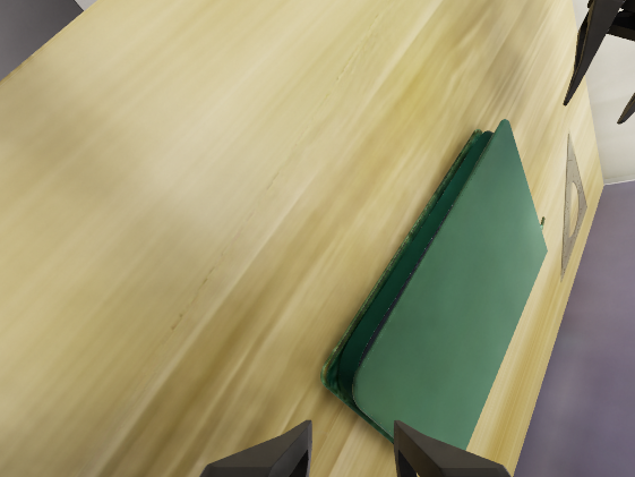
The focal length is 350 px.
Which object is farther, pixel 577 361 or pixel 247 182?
pixel 577 361

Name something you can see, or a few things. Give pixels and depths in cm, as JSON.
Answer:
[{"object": "clear set square", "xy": [577, 180], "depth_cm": 54.7}]

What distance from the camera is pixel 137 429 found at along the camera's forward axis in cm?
16.1

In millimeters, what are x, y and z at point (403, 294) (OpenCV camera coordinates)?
(60, 39, 230)

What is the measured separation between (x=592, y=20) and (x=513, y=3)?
0.398ft

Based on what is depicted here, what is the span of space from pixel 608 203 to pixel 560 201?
22.8 centimetres

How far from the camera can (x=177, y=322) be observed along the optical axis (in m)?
0.172

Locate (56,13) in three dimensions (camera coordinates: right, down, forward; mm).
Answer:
(-367, -316, 565)

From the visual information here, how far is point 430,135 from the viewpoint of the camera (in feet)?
0.966

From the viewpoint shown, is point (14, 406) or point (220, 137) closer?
point (14, 406)

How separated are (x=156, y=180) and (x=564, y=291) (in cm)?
63.2

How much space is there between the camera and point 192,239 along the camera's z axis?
0.177m

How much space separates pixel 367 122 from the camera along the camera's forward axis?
0.248m

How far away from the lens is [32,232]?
14.2 cm

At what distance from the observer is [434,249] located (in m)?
0.249

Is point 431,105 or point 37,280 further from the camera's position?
point 431,105

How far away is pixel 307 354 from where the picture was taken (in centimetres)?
21.9

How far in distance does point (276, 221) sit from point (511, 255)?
9.95 inches
